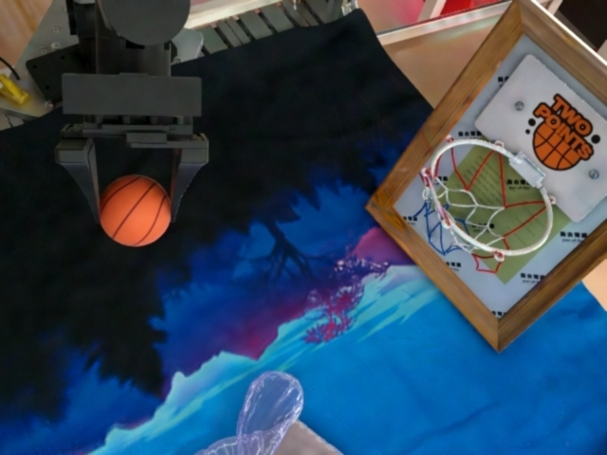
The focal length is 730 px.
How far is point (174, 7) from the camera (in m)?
0.484
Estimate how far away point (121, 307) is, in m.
0.872
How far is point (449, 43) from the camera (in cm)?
152.7
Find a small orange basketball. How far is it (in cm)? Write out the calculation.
Position in the image: (123, 215)
Edges: (134, 174), (134, 246)
Span in pixels = 246 - 174 = 72 px
Real span ~ 6.2 cm
Distance from the camera = focal length * real span / span in pixels = 730 * 6.2 / 72 = 62.9 cm
